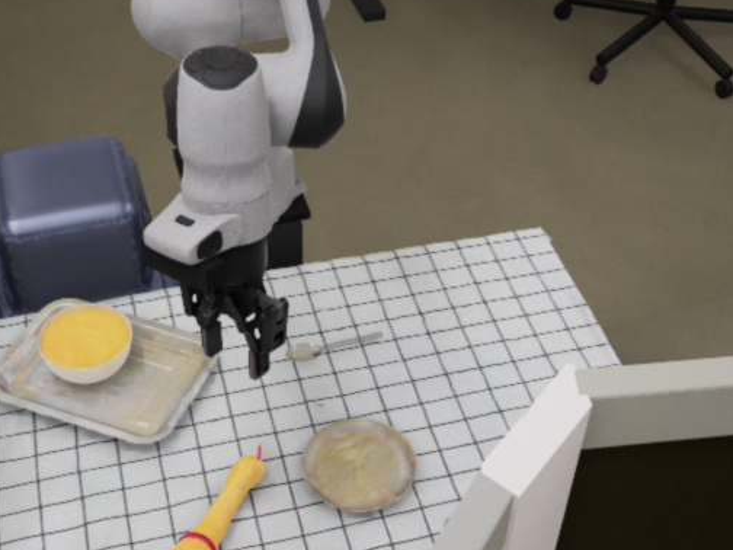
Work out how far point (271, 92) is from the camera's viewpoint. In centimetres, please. 110 centimetres.
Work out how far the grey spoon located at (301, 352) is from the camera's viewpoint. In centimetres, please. 144 centimetres.
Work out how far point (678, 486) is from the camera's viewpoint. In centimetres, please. 44 centimetres.
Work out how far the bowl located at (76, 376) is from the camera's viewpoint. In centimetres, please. 135 centimetres.
